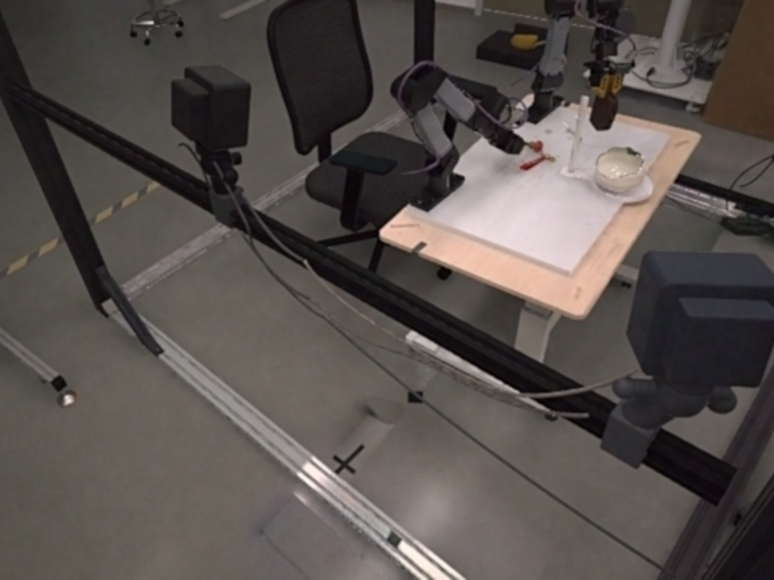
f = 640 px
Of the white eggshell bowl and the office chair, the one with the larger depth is the office chair.
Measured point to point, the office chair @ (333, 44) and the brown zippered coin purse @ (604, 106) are three feet apart.
